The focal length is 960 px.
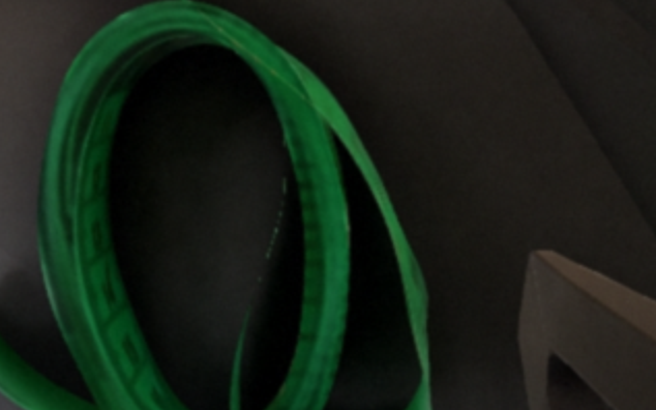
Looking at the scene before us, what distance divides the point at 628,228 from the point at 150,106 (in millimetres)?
86

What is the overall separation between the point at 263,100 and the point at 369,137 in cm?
1.9

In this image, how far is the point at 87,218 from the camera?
156 mm

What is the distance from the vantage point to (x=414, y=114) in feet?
0.55

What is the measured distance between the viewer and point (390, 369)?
17.0cm

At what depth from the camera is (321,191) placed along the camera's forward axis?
0.15 m

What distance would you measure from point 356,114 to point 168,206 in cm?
3.6

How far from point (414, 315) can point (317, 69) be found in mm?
46

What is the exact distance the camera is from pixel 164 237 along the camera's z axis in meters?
0.17

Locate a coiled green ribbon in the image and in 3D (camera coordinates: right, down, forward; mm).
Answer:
[85, 255], at (-39, 8, 154)

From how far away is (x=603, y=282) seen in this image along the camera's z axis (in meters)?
0.11

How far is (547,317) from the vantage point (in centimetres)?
11.8

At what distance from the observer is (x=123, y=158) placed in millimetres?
167

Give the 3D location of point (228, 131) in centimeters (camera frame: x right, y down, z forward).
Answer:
(-1.7, -1.3, 16.7)

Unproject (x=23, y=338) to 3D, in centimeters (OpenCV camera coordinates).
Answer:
(-5.3, 2.3, 16.7)
